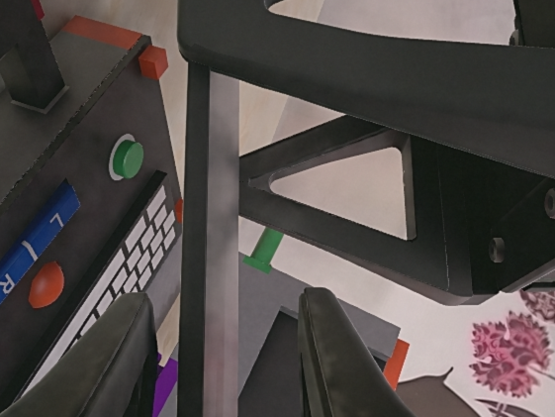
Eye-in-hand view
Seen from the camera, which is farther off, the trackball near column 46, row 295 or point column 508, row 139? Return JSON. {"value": "trackball near column 46, row 295"}
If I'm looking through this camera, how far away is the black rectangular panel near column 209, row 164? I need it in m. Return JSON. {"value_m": 0.103}
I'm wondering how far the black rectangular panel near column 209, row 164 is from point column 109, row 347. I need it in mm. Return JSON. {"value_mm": 35}
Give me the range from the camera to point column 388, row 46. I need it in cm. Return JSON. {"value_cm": 9.8}
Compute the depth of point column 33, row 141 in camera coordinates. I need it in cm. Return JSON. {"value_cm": 23.6}
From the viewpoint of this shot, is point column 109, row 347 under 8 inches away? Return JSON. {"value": true}
